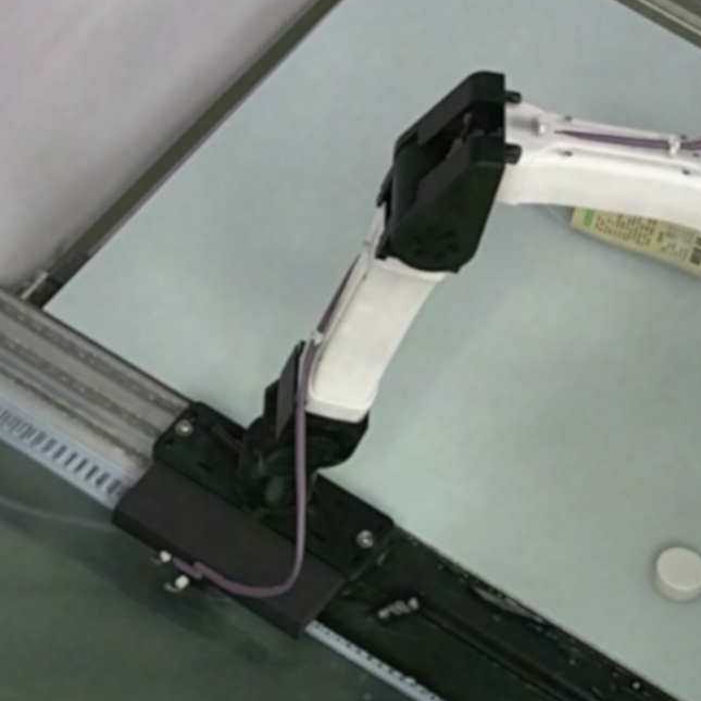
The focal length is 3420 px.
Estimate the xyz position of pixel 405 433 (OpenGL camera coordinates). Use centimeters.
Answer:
(4.6, -6.9, -285.4)

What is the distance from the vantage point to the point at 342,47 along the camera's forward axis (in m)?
3.129

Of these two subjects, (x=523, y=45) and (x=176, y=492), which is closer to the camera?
(x=176, y=492)

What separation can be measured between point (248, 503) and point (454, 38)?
613mm

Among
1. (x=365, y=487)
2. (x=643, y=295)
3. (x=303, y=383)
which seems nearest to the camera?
(x=303, y=383)

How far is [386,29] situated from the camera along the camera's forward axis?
3.153 metres

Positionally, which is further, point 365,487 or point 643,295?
point 643,295

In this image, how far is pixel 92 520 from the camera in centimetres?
274.4

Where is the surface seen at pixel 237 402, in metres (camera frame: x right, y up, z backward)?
(-0.094, -0.043, -2.844)

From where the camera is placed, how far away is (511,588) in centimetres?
277.0

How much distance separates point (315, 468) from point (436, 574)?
158mm

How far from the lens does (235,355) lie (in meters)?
2.876

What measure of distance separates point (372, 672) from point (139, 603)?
19.2 centimetres

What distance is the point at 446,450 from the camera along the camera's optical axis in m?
2.850

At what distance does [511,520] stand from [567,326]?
22.3 cm

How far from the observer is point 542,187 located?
2.438 metres

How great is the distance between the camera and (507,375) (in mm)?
2913
